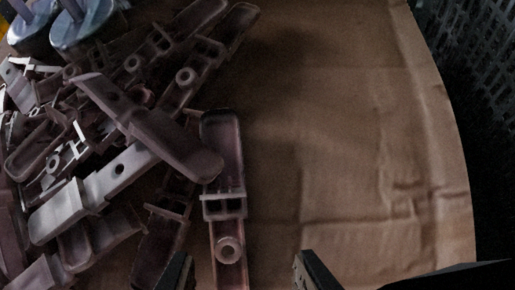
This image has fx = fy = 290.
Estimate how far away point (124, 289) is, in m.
0.123
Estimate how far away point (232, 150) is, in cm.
14.1
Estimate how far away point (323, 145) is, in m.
0.147
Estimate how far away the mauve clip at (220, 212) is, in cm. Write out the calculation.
Physical span: about 2.0 cm
Edge pixels: (203, 214), (248, 210)
Span in the image = sqrt((248 - 203)^2 + (214 - 210)^2) = 45 px
Distance = focal length * physical span / span in the image = 290 * 2.0 / 45 = 12.9 cm
